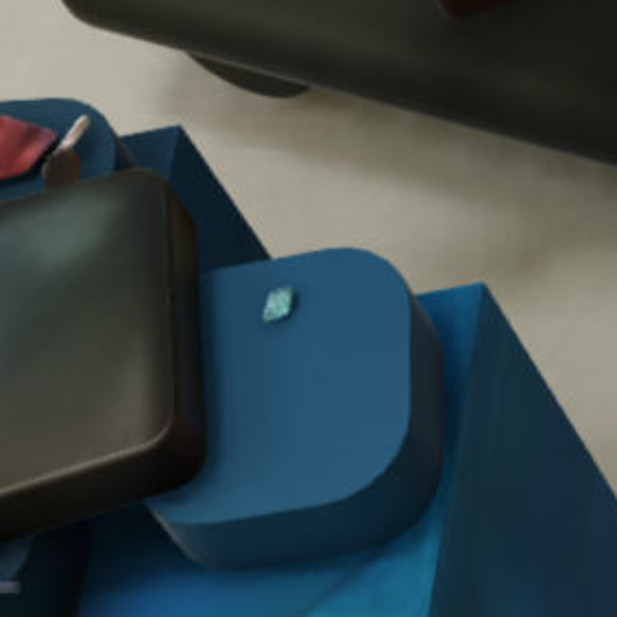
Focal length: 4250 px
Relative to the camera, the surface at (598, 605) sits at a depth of 1.80 m.
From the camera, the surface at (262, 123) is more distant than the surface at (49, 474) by 0.53 m.
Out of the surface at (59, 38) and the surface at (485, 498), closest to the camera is the surface at (485, 498).
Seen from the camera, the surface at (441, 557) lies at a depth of 1.63 m.
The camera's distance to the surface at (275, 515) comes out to 1.62 m.
